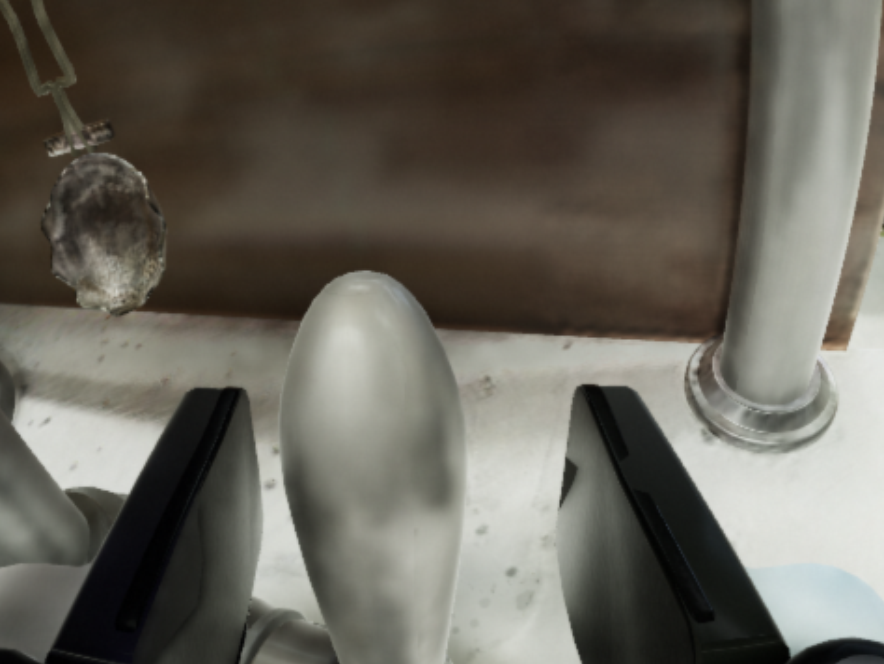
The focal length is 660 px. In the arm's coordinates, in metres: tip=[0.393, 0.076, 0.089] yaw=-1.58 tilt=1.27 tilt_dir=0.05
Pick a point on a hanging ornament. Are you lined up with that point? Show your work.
Hanging ornament: at (112, 239)
Going straight down, the gripper lands at: (431, 541)
Offset right in the picture ~ -0.076 m
Offset up in the picture ~ 0.086 m
Picture right, in the arm's axes = (cos(yaw), sin(yaw)) = (cos(-1.58), sin(-1.58)) = (-0.009, -1.000)
Picture up, in the arm's axes = (-sin(yaw), cos(yaw)) = (1.000, -0.009)
Move = offset right * picture right + offset up * picture up = -0.076 * (-0.009, -1.000) + 0.086 * (1.000, -0.009) = (0.087, 0.075) m
New position = tip + move = (0.393, 0.076) + (0.087, 0.075) = (0.480, 0.151) m
Distance to move = sqrt(0.087**2 + 0.075**2) = 0.115 m
Lined up (within 0.02 m)? 0.115 >= 0.02, so no
